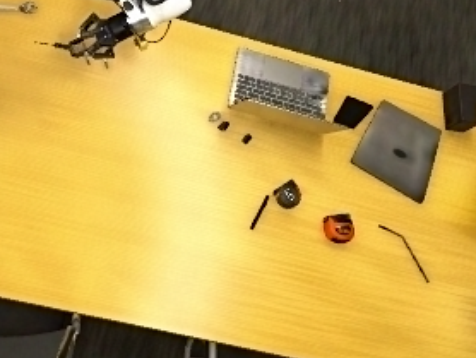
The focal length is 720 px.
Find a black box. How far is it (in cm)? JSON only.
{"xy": [456, 98], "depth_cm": 229.2}
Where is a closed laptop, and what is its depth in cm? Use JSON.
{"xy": [403, 165], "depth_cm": 221.5}
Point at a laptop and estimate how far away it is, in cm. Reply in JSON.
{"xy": [283, 93], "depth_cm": 220.8}
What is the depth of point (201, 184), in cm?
202.4
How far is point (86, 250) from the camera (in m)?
1.860
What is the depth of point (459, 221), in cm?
220.1
